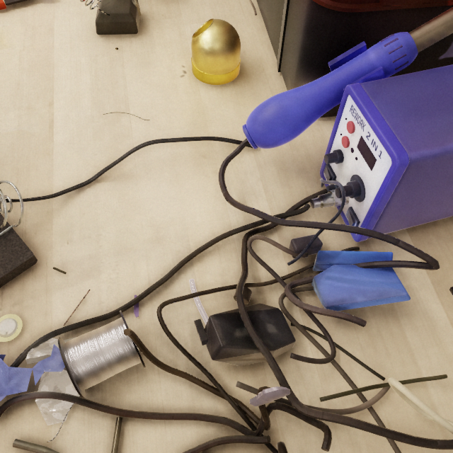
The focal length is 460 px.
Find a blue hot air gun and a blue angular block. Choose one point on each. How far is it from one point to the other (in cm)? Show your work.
Blue hot air gun: pixel (289, 115), depth ≈ 46.0 cm
Blue angular block: pixel (331, 289), depth ≈ 42.4 cm
Gap in the image plane ≈ 17.2 cm
Depth gap = 46.0 − 42.4 = 3.6 cm
Distance = √(gap in the image plane² + depth gap²) = √(17.2² + 3.6²) = 17.6 cm
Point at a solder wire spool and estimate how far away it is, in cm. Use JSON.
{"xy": [108, 345], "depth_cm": 37.2}
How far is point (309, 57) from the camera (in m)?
0.51
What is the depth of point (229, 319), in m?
0.39
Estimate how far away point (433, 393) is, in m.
0.40
